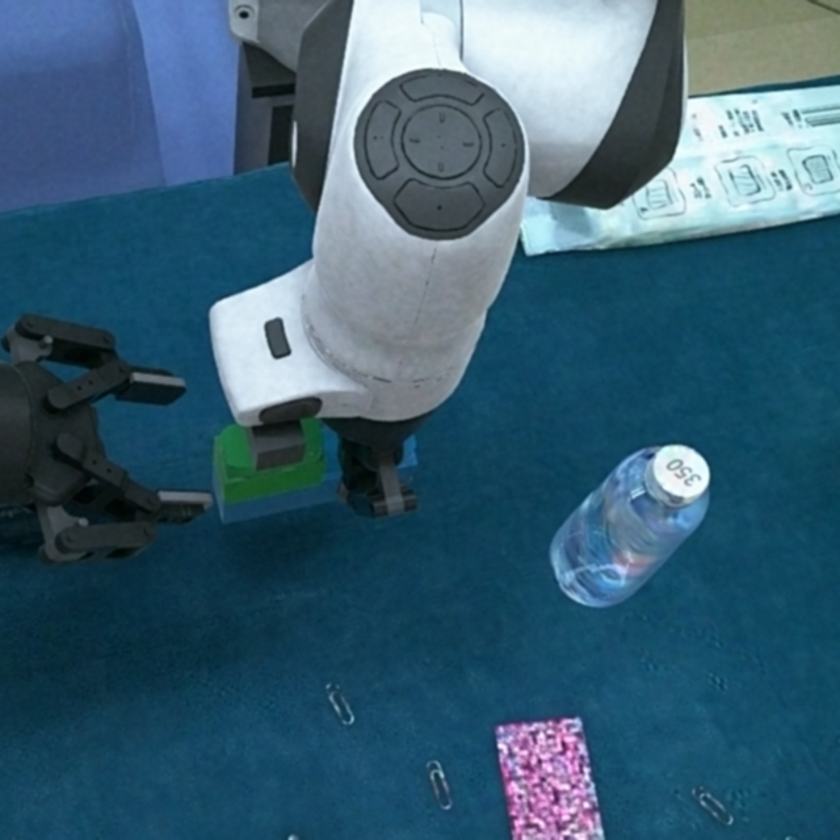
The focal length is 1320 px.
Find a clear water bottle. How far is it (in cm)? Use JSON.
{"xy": [616, 521], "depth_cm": 77.0}
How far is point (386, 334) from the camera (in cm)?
58.0
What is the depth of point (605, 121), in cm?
58.8
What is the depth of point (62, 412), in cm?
69.3
